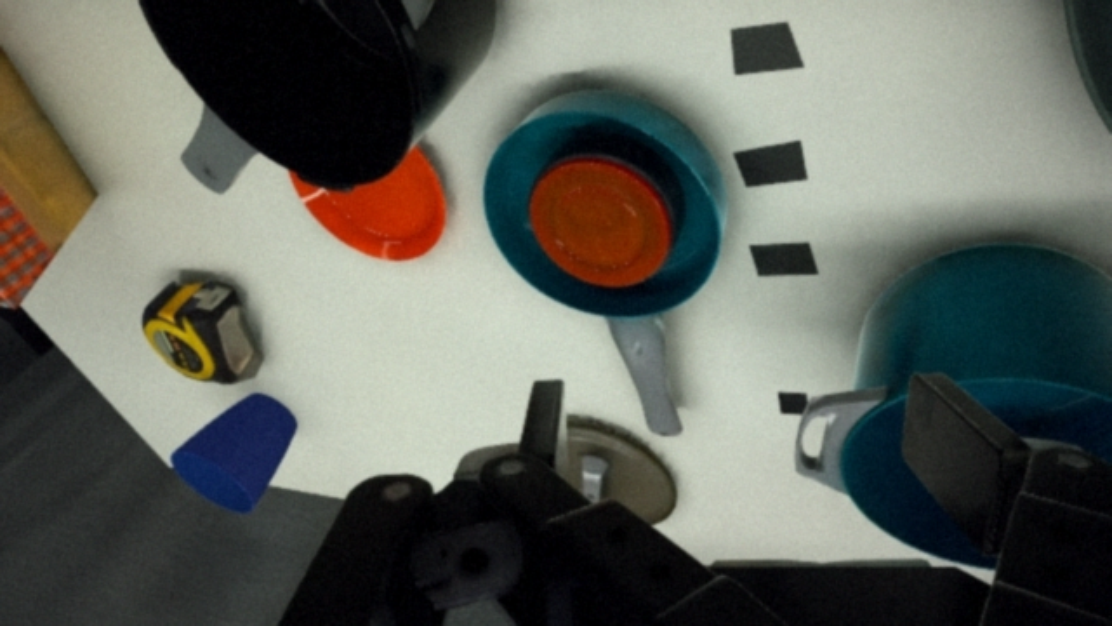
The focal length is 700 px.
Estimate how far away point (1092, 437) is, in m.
0.305
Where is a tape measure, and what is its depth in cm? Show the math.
Pixel: (195, 331)
Edge pixels: (179, 283), (219, 383)
Apparent size = √((219 − 179)² + (383 − 283)²) = 108 px
Physical size ≈ 8.0 cm
Depth = focal length × physical size ÷ apparent size = 700 × 8.0 ÷ 108 = 51.9 cm
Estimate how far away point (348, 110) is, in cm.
32.1
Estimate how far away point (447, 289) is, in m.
0.429
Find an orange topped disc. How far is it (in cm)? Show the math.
Pixel: (619, 213)
Edge pixels: (537, 173), (676, 243)
Apparent size = √((676 − 537)² + (243 − 173)²) = 156 px
Physical size ≈ 7.0 cm
Depth = focal length × physical size ÷ apparent size = 700 × 7.0 ÷ 156 = 31.4 cm
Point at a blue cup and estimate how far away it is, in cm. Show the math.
Pixel: (251, 435)
Edge pixels: (203, 496), (266, 394)
Apparent size = √((266 − 203)² + (496 − 394)²) = 120 px
Physical size ≈ 10.0 cm
Depth = focal length × physical size ÷ apparent size = 700 × 10.0 ÷ 120 = 58.3 cm
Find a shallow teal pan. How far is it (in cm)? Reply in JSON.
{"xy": [643, 357], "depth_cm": 37.2}
